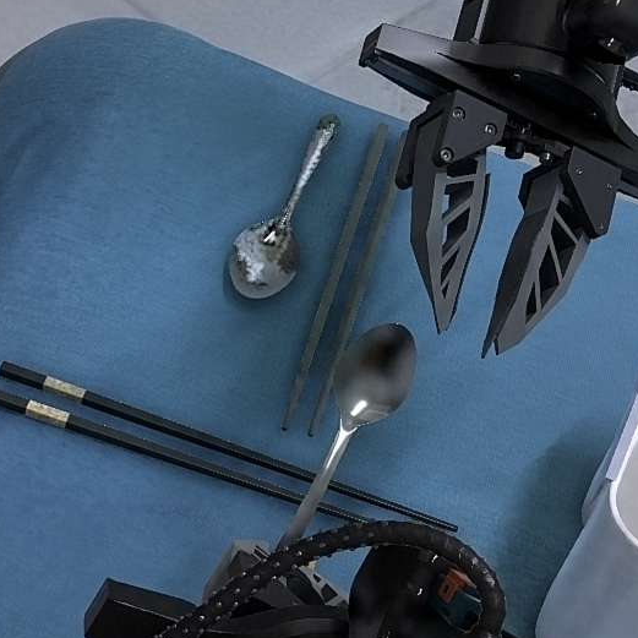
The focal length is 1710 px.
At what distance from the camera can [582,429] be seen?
0.93 m

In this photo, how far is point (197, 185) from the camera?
97.2 centimetres

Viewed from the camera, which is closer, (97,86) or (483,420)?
(483,420)

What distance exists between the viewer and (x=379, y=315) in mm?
942

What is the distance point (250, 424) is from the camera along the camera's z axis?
0.87 metres

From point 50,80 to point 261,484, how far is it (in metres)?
0.32

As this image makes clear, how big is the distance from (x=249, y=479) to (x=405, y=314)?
0.510 ft

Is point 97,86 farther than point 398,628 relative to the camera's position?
Yes

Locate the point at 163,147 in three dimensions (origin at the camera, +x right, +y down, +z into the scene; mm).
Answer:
(-89, -99, 985)

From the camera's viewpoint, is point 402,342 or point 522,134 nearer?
point 402,342

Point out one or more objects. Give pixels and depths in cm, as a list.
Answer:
- black chopstick (131,416): 85.3 cm
- grey chopstick (375,236): 96.9 cm

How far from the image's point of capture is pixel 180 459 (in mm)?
842

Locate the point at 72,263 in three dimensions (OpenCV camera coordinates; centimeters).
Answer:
(-13.1, -2.9, 91.4)

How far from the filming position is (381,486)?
2.849 ft

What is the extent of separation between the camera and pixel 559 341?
37.89 inches

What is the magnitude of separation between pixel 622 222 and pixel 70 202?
0.34 m

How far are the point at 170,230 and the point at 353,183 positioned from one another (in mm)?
123

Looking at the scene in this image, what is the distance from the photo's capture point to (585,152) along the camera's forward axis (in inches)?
27.81
